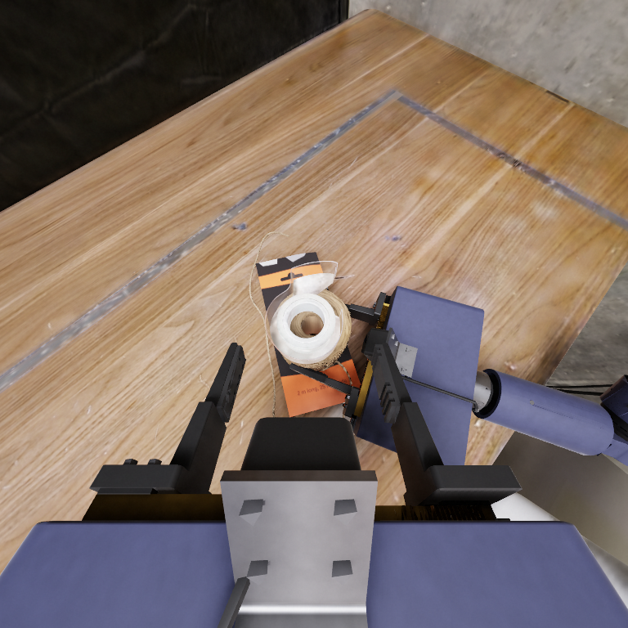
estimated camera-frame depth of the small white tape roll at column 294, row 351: 0.186 metres
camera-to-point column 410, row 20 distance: 0.544 metres
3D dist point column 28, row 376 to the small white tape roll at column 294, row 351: 0.355 metres
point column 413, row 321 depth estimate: 0.222 metres
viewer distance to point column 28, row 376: 0.288 metres
